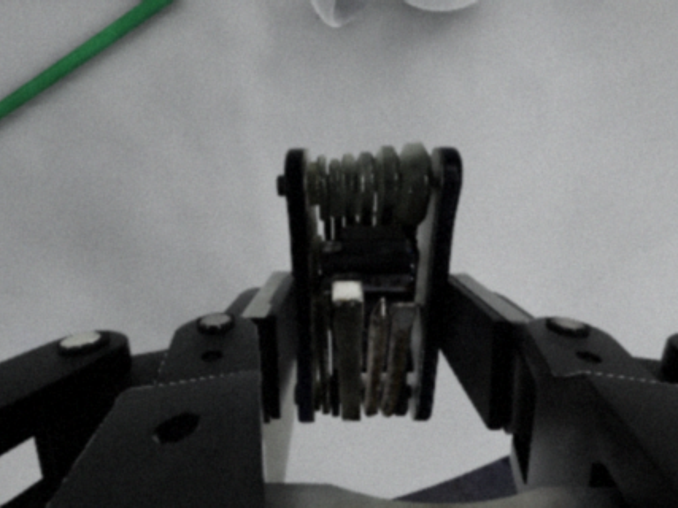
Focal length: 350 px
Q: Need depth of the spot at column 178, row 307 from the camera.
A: 27.4 centimeters or so.
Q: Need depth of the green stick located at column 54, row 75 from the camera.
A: 21.4 centimeters or so.
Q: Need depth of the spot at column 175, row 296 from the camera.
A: 27.1 centimeters or so.
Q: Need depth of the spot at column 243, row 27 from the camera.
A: 21.1 centimeters or so.
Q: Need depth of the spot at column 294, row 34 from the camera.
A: 21.3 centimeters or so.
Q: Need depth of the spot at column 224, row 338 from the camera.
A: 5.2 centimeters or so.
